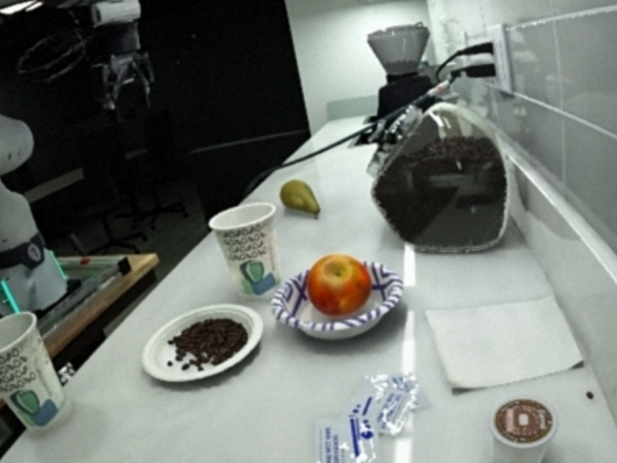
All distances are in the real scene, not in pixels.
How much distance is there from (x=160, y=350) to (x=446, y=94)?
61.5 centimetres

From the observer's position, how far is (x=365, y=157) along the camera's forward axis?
125.4 cm

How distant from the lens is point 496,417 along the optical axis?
25.2cm

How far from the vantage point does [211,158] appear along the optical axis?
2.491 meters

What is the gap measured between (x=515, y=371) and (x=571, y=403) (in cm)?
6.5

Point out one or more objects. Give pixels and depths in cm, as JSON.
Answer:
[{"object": "fruit", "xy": [328, 282], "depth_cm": 46.8}, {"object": "white napkin", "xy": [504, 331], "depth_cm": 40.2}, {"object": "paper cup", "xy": [30, 380], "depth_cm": 35.1}, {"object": "white plate", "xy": [157, 347], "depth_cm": 48.6}, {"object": "wipe packet", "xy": [392, 413], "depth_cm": 33.4}]

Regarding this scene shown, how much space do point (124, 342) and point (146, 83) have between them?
464 millimetres

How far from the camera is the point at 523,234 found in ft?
1.914

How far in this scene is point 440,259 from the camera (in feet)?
1.899

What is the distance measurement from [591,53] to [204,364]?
497 millimetres

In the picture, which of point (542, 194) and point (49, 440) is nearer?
point (49, 440)

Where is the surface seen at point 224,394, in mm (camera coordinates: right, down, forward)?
(-85, 163, 402)

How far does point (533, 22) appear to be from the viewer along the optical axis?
428 millimetres

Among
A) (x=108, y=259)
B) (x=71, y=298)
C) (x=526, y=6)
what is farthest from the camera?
(x=108, y=259)

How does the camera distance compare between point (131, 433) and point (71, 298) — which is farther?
point (71, 298)

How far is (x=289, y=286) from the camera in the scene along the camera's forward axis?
0.518m

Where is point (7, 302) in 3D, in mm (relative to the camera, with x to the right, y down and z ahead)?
(-630, 144, 734)

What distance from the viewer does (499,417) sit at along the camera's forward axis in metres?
0.251
